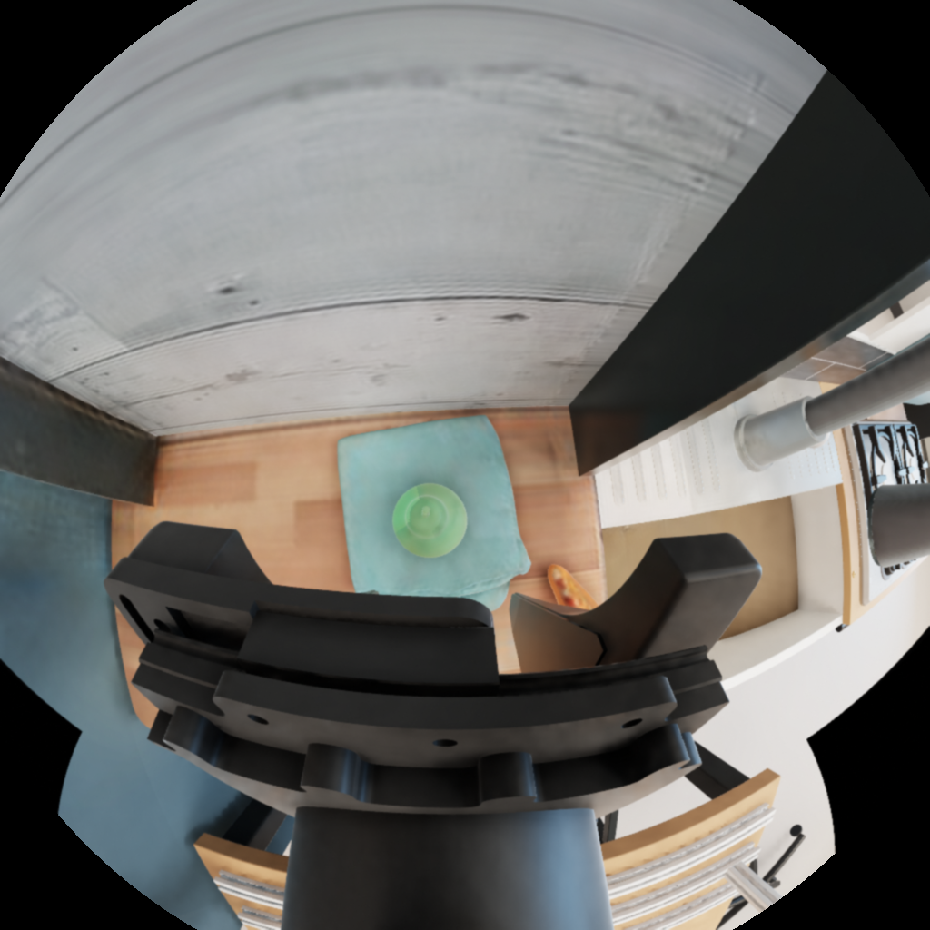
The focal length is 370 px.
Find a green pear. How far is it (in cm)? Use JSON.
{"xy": [418, 519], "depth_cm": 16.9}
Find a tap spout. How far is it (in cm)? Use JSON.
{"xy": [856, 398], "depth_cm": 13.1}
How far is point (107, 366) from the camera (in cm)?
12.1
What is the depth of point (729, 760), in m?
0.631
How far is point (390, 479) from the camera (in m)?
0.222
